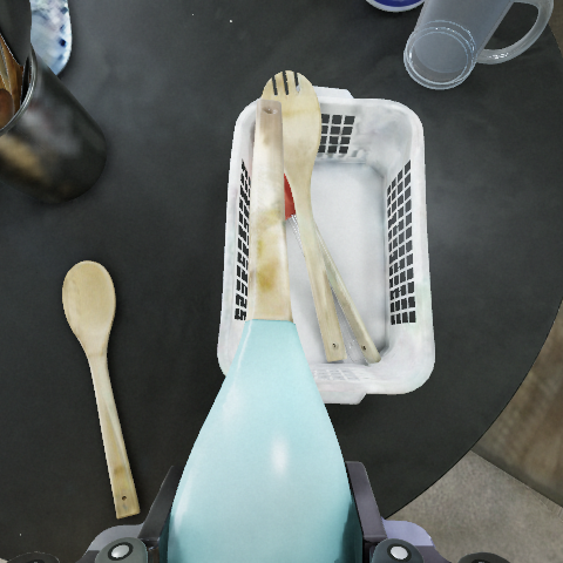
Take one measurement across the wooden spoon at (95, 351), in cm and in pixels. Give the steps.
Actual size ≈ 29.3 cm
Opposite edges: (84, 261), (116, 515)
Apparent size = √((116 - 84)² + (515 - 261)²) = 256 px
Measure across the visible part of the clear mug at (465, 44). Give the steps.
Actual size ≈ 14.2 cm
Opposite edges: (406, 44), (531, 44)
Apparent size = 531 - 406 = 125 px
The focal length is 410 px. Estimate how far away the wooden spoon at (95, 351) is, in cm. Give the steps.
Depth = focal length · actual size / apparent size = 410 · 29.3 / 256 = 46.9 cm
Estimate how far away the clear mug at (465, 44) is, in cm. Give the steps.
Depth = focal length · actual size / apparent size = 410 · 14.2 / 125 = 46.6 cm
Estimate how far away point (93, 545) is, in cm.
10.8
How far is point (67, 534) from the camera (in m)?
0.459
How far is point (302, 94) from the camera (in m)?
0.404
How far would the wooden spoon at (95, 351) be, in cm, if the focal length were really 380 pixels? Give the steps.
Depth = focal length · actual size / apparent size = 380 · 29.3 / 256 = 43.5 cm
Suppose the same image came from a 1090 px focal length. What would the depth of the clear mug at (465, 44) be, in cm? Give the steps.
Depth = focal length · actual size / apparent size = 1090 · 14.2 / 125 = 123.8 cm
